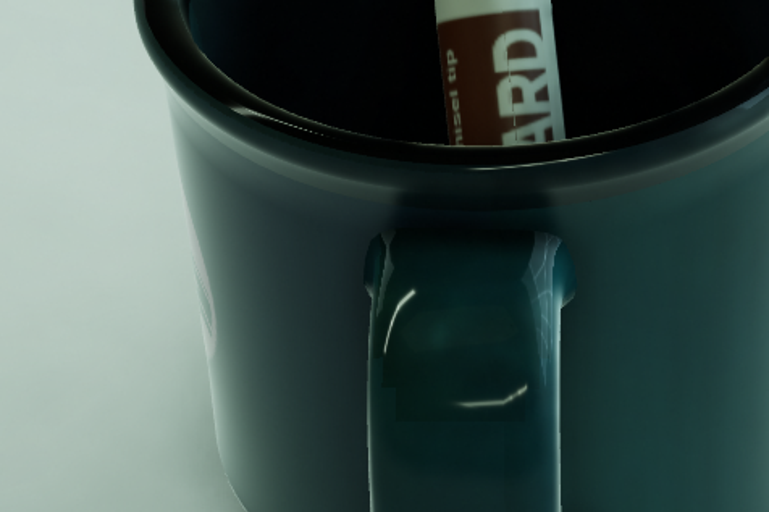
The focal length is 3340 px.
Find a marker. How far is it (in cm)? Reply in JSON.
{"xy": [483, 4], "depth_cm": 50.2}
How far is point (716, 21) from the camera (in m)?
0.524
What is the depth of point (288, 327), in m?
0.483
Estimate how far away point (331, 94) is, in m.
0.544
